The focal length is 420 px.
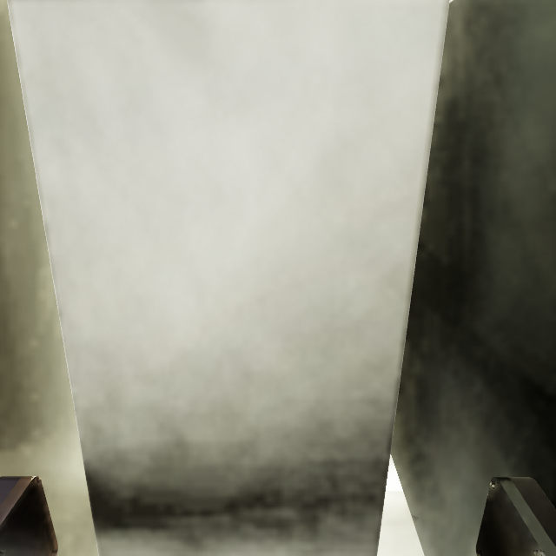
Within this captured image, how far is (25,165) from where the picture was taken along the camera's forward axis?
152mm

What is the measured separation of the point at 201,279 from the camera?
0.235 feet

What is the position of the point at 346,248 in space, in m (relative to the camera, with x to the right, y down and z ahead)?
(0.011, -0.005, 0.070)

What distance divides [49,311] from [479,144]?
0.583ft

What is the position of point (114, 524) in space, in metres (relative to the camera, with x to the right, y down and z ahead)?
(-0.035, 0.052, 0.090)

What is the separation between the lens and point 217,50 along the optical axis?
0.198 feet

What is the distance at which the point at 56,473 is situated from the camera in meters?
0.178

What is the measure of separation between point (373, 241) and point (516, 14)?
11.6 centimetres

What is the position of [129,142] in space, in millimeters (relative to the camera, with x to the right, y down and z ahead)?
(-23, -21, 65)

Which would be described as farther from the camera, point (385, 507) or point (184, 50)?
point (385, 507)

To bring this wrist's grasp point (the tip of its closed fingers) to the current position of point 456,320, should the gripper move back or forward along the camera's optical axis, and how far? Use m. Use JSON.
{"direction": "forward", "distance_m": 0.078}

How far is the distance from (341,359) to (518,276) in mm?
82

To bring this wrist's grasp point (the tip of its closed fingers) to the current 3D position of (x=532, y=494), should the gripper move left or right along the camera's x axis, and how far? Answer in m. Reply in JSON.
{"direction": "right", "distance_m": 0.046}

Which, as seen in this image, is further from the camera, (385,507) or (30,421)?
(385,507)

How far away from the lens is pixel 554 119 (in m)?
0.113

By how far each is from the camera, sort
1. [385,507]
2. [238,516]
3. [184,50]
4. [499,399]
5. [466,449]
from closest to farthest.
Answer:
[184,50] < [238,516] < [499,399] < [466,449] < [385,507]

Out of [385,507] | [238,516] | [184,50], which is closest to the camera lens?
[184,50]

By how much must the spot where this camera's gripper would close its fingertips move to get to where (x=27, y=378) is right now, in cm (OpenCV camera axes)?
(-9.0, -0.4, 6.1)

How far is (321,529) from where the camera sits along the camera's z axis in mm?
90

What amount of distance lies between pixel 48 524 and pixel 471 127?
179 mm

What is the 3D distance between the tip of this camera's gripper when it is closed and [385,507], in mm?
227

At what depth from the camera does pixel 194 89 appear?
62 mm

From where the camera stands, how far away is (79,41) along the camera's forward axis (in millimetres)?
60

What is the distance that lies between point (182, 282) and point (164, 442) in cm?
3.4

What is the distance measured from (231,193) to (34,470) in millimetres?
154

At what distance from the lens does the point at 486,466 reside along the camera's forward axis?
0.478 feet
